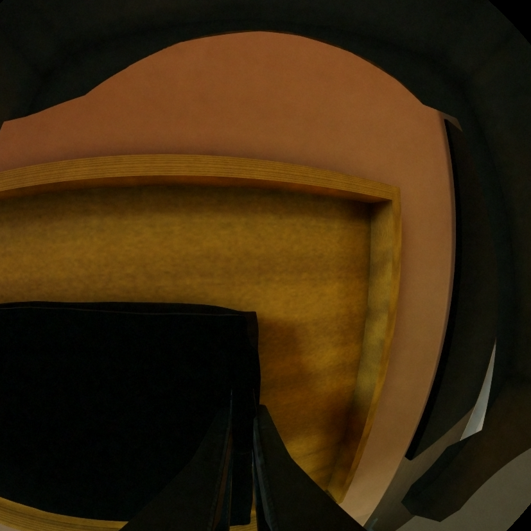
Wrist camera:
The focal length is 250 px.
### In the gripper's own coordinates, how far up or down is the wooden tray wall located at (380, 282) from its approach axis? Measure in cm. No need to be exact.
The gripper's vertical error to the wooden tray wall located at (380, 282), expressed in its own frame, is 4cm up.

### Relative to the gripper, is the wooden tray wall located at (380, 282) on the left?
nope

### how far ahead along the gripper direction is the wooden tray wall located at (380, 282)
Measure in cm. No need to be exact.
The wooden tray wall located at (380, 282) is 5cm ahead.

